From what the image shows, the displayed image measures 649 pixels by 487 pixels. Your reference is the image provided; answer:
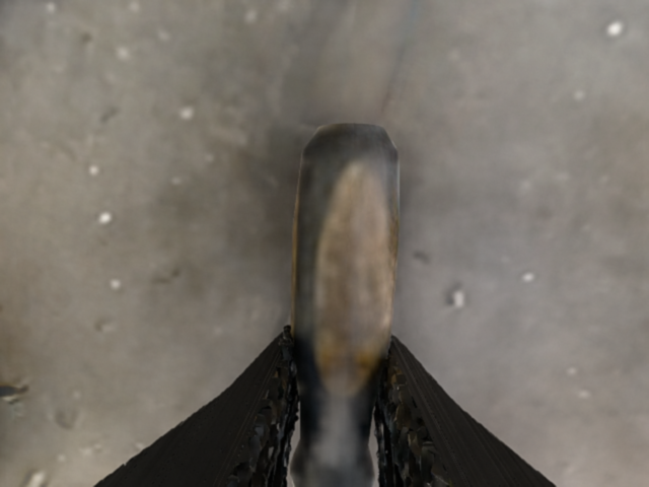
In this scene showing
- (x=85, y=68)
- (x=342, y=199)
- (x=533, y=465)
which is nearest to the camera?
(x=342, y=199)

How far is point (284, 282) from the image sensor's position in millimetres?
119

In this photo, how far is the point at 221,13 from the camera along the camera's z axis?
0.341 feet

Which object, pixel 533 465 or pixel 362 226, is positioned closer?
pixel 362 226

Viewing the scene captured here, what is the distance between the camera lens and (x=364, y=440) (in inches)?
3.35

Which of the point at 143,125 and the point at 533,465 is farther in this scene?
the point at 533,465

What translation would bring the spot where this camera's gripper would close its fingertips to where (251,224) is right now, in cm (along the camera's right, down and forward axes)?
(-2.6, -3.3, 1.8)

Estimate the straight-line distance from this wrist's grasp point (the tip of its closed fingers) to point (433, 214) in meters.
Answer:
0.050

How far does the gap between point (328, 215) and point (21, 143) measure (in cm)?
10.2

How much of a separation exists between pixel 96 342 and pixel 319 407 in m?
0.086

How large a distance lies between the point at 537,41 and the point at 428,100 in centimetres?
3.4

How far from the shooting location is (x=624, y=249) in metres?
0.115

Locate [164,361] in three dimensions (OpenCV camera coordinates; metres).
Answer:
(-0.053, 0.039, 0.125)

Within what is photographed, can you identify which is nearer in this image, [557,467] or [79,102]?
[79,102]

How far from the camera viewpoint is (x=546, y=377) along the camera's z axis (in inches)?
4.89

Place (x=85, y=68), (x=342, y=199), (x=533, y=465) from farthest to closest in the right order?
(x=533, y=465)
(x=85, y=68)
(x=342, y=199)

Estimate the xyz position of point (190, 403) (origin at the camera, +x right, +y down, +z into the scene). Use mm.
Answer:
(-46, 55, 128)

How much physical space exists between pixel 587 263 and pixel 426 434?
0.311ft

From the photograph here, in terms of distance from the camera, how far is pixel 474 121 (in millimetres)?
109

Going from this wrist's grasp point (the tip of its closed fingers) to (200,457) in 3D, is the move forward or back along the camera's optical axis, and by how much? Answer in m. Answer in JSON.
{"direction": "back", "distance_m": 0.052}

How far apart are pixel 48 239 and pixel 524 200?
0.148m

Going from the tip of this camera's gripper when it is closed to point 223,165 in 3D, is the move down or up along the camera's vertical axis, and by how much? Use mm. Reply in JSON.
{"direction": "up", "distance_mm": 51}

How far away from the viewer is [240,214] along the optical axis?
0.115 metres

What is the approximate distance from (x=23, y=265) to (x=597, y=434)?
0.198m

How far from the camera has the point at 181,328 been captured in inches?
4.82

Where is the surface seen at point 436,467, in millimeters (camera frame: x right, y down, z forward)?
(14, 27, 46)

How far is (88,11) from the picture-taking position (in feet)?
0.342
